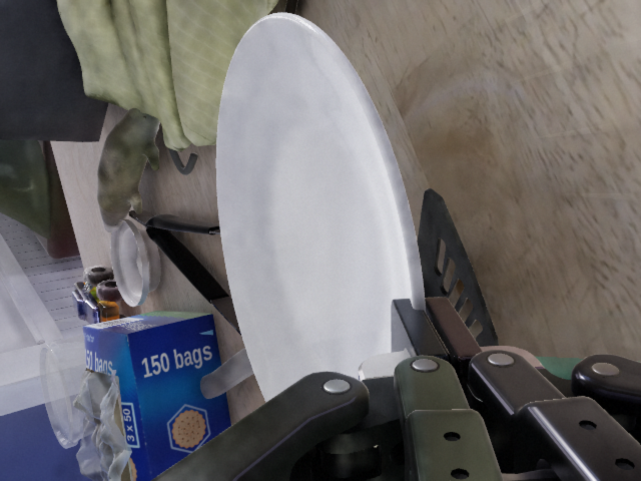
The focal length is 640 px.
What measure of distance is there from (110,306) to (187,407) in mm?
205

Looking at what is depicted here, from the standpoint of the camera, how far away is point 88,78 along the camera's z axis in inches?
21.31

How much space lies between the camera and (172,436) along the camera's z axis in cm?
51.1

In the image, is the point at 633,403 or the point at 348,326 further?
the point at 348,326

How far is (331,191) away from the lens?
22.1 centimetres

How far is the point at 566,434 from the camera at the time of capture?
9.2cm

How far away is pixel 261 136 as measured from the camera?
264mm

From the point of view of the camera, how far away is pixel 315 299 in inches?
9.82

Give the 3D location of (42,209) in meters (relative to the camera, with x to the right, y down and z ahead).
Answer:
(-0.580, -0.064, 1.330)

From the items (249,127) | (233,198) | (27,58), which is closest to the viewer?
(249,127)

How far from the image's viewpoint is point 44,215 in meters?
1.338

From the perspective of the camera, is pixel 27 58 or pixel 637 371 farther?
pixel 27 58

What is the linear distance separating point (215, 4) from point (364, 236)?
0.804 ft

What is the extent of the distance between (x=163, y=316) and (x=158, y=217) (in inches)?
3.54

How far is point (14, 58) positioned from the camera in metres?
0.507

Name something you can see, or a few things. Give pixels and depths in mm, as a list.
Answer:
- toy crocodile (112, 166): 566 mm
- black slotted turner (437, 216): 251 mm

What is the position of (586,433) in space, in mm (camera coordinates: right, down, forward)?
(38, 28, 92)

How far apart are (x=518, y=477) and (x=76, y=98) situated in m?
0.570
